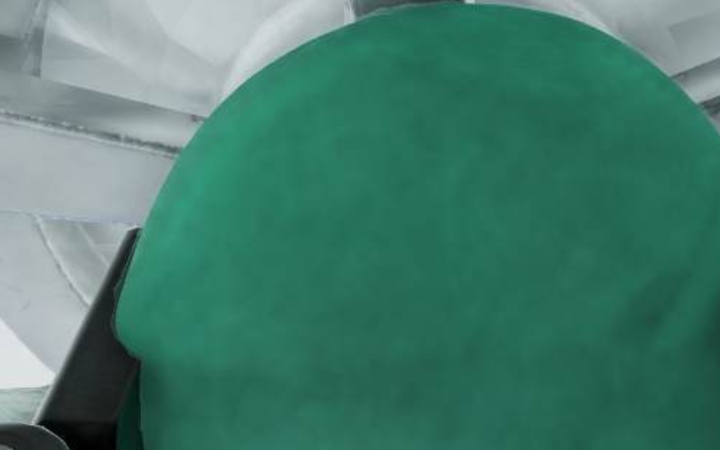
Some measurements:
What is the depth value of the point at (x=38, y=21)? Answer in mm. The point at (x=38, y=21) has a depth from the camera of 163 millimetres.
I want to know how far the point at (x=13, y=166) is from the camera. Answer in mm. In camera coordinates, the point at (x=13, y=166) has a depth of 154 millimetres.
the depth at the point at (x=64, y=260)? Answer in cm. Measured from the camera, the point at (x=64, y=260) is 18.3 centimetres away.
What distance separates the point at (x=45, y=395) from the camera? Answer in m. Relative to the camera, the point at (x=45, y=395) sits at a depth of 0.111 metres.
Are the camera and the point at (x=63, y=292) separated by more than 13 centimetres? Yes
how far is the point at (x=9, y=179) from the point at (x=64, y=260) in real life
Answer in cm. Going straight from the point at (x=64, y=260) to the point at (x=9, y=179) covers 3.0 centimetres.
